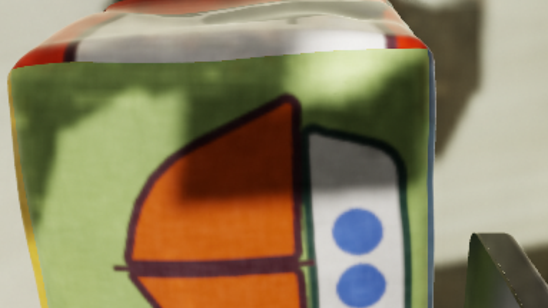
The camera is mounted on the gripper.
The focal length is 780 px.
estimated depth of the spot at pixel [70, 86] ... 0.13 m
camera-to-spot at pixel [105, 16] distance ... 0.17 m
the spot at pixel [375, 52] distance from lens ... 0.13 m
